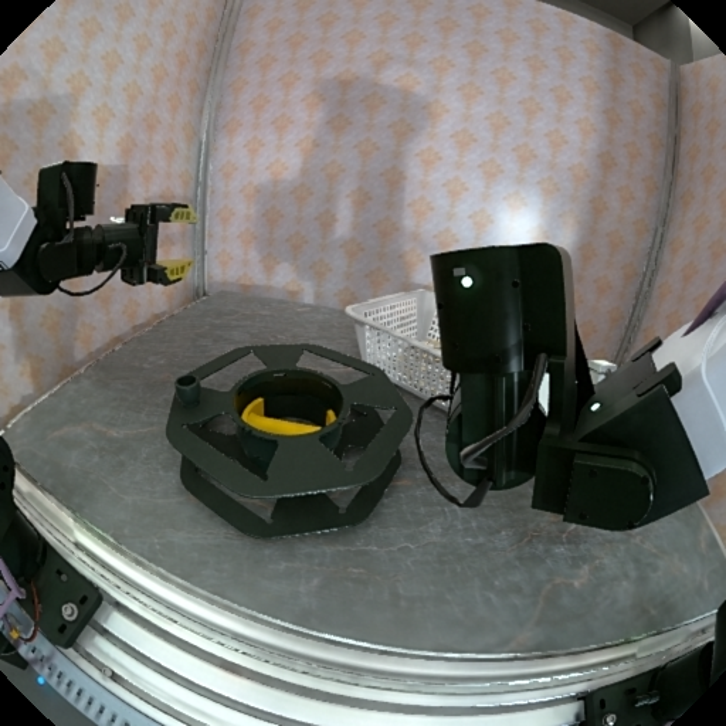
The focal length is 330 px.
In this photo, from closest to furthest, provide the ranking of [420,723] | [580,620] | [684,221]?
1. [420,723]
2. [580,620]
3. [684,221]

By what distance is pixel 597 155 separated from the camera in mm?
520

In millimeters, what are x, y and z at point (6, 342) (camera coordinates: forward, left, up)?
(302, 579, 33)

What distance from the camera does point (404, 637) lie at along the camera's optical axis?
198mm

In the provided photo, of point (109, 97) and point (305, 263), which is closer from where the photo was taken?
point (109, 97)

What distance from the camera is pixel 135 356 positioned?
498 mm

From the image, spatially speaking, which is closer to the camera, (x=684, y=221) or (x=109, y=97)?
(x=109, y=97)

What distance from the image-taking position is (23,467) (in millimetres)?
242

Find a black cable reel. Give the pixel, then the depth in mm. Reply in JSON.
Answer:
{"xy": [319, 451], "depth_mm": 282}

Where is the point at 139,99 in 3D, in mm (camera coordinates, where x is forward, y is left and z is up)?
(407, 463, 545)

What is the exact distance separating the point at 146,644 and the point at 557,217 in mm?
961

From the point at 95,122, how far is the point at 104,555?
68.4cm

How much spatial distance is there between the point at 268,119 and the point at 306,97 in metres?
0.110

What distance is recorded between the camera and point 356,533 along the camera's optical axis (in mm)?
288

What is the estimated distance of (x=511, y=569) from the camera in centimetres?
25.8

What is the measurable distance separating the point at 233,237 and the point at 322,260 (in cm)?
26.0

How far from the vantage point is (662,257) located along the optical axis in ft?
1.864

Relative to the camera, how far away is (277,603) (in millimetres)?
213
